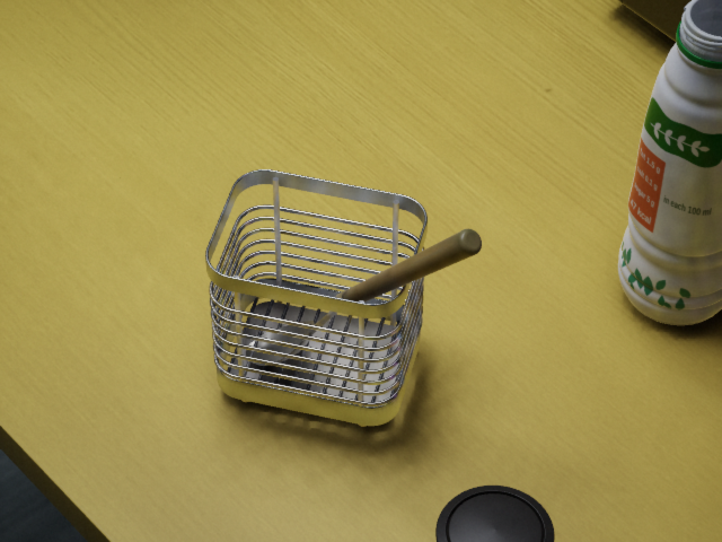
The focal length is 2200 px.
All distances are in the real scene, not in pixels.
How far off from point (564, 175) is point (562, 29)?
124 mm

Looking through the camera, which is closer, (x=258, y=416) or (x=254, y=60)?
(x=258, y=416)

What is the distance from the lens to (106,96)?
1.29 m

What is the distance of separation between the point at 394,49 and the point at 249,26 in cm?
9.0

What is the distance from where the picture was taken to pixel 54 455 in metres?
1.12

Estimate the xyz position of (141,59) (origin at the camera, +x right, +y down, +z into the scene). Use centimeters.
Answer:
(-13.1, -12.6, 131.7)

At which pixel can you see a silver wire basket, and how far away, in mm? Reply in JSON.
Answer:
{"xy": [345, 383], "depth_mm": 1137}

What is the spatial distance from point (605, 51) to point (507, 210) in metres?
0.15

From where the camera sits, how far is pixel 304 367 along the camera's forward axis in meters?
1.15

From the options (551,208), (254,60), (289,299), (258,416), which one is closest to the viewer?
(289,299)

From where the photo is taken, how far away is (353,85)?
1302mm

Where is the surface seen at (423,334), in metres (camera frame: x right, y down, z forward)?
(0.033, 0.034, 1.173)

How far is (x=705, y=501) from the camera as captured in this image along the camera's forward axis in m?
1.10

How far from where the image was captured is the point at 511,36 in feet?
4.37

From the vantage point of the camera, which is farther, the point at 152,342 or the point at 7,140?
the point at 7,140

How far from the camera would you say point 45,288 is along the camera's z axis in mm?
1194

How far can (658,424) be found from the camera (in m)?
1.13

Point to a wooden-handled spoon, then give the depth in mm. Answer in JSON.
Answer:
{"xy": [441, 251], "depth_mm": 1018}

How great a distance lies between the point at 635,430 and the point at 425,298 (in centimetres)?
13.9
